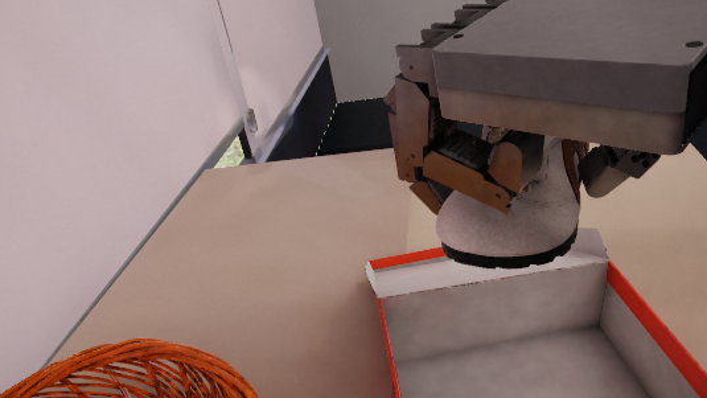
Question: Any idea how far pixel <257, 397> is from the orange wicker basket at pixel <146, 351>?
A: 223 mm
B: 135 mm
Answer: B

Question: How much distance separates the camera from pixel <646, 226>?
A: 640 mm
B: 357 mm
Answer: A

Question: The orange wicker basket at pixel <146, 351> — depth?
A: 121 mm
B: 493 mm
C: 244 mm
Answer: B

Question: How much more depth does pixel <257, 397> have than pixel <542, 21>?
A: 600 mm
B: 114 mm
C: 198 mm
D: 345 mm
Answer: C

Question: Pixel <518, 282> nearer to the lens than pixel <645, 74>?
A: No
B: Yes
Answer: A

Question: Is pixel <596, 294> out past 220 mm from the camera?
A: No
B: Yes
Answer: B

